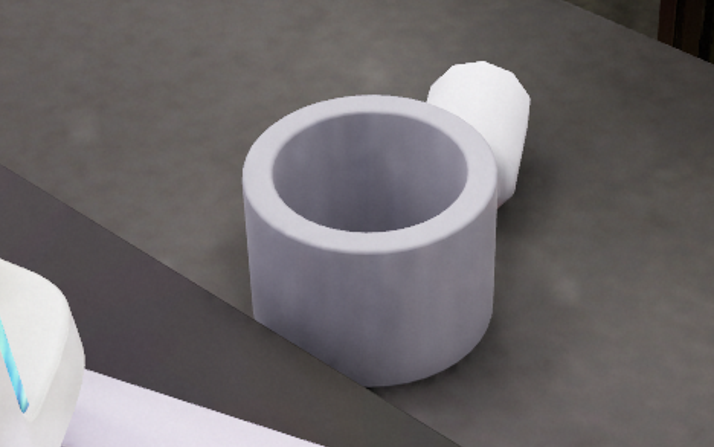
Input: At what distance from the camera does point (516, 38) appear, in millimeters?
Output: 440 mm
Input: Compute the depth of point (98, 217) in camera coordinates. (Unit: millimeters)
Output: 389 mm
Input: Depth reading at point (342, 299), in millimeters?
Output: 330 mm
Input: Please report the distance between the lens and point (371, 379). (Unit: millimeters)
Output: 342 mm
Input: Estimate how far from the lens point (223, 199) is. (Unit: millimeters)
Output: 393 mm
